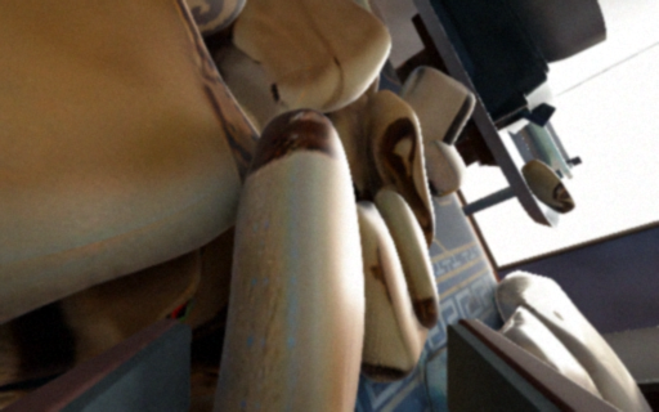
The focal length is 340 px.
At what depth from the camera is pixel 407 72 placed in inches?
24.50

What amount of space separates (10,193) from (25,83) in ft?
0.069

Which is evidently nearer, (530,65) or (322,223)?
(322,223)

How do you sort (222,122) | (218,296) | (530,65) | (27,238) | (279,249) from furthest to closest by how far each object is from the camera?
(530,65) > (218,296) > (222,122) > (279,249) > (27,238)

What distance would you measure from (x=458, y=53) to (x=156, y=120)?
0.571m

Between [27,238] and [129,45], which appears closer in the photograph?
[27,238]

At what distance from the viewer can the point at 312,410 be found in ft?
0.221

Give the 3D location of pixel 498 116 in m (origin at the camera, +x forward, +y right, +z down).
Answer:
(0.530, 0.262, -0.139)

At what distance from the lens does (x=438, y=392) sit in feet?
0.869

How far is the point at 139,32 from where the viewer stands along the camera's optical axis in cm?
8.4

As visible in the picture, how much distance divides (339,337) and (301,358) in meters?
0.015

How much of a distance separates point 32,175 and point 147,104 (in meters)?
0.030

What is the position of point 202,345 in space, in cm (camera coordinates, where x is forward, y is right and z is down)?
(12.2, -4.5, 5.0)

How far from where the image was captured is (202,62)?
0.104m

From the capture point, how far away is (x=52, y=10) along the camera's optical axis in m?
0.069

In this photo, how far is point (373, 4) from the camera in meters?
0.426

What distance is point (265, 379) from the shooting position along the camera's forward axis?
6.8 cm
